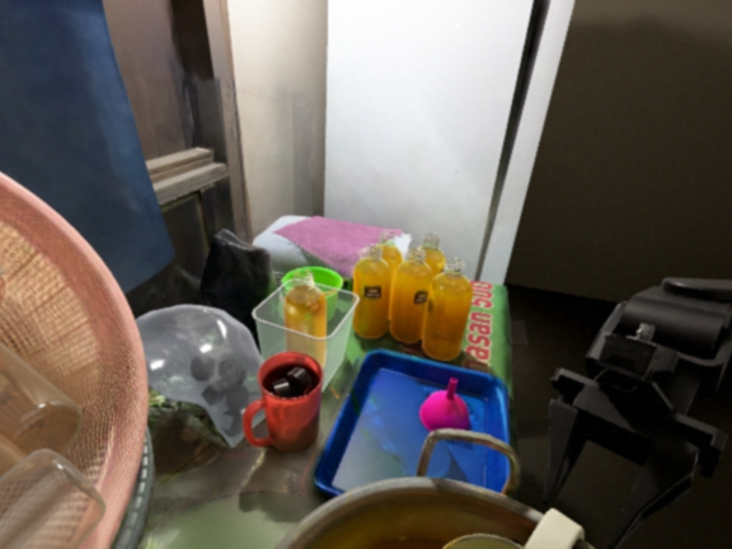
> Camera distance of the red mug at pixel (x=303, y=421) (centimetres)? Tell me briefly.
Looks like 39.8 cm.
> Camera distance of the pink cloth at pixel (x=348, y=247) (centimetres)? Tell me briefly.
Looks like 74.6 cm.
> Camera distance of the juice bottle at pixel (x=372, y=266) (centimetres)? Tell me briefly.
Looks like 57.2 cm.
